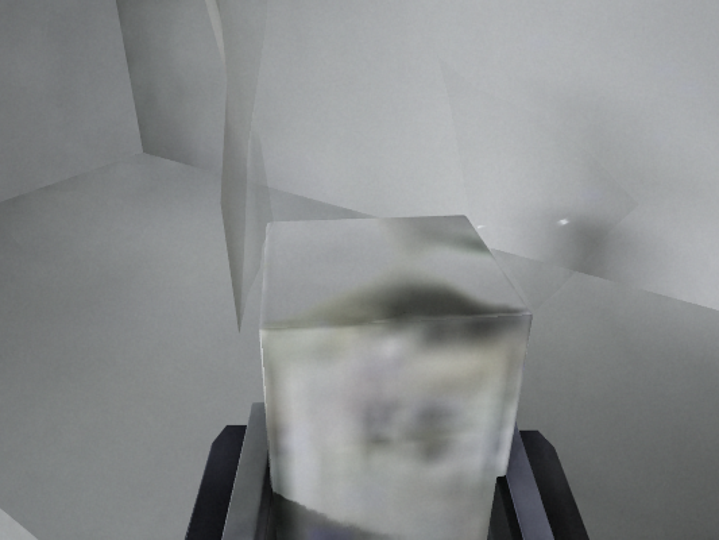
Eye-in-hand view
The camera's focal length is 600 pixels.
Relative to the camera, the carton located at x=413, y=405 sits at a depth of 3.7 inches.
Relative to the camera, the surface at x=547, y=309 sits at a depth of 11.9 inches.
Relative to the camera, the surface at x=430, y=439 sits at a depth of 3.8 inches.
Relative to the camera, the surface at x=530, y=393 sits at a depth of 9.8 inches.
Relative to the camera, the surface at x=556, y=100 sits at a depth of 11.9 inches.
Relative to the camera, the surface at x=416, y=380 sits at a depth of 3.6 inches.
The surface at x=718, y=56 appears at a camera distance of 10.2 inches.
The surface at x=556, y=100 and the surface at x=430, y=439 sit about 9.8 inches from each other.
